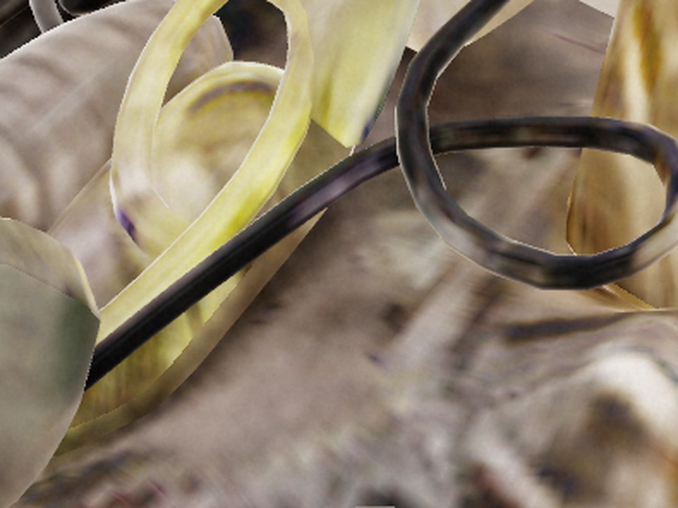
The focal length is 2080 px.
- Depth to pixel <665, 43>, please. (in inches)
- I'd say 11.2 inches.
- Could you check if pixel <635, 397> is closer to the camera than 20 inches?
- Yes
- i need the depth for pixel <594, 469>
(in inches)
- Its depth is about 10.0 inches.
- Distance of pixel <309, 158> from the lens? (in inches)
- Somewhere near 11.5 inches.
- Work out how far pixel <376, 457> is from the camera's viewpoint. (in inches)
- 10.5 inches from the camera.
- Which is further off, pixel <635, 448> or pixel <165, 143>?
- Pixel <165, 143> sits farther back.
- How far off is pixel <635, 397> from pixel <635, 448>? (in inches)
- approx 0.3 inches
